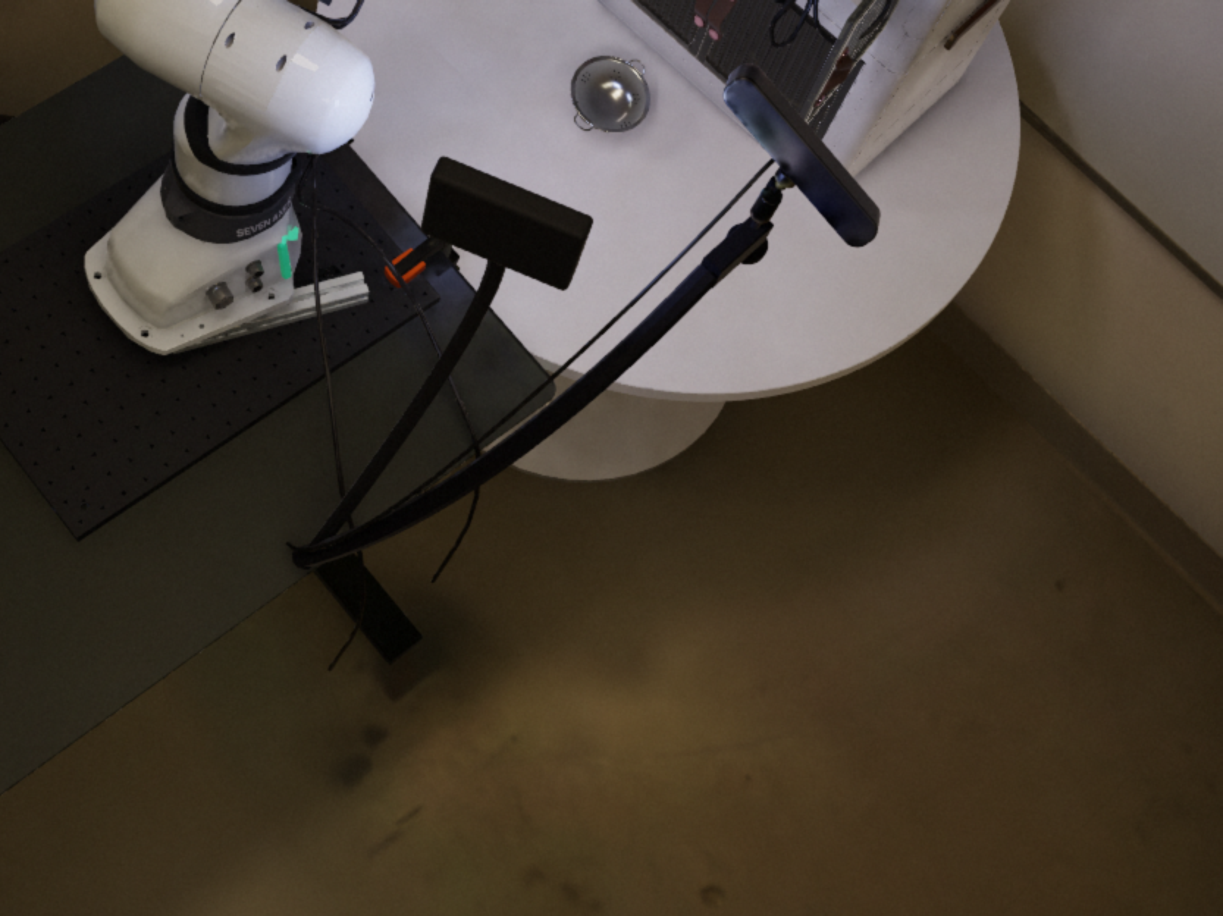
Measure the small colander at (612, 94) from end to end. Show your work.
Actual span: about 10.0 cm
Opposite edges: (571, 94), (650, 94)
Span in the image = 650 - 571 = 79 px
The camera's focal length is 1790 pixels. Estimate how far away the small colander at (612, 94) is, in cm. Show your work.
Depth = focal length * actual span / span in the image = 1790 * 10.0 / 79 = 226.6 cm
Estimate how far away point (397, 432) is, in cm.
160.8
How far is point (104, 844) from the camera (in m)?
2.532
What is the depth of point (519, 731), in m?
2.669
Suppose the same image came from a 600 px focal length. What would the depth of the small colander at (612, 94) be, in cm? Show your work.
Depth = focal length * actual span / span in the image = 600 * 10.0 / 79 = 75.9 cm
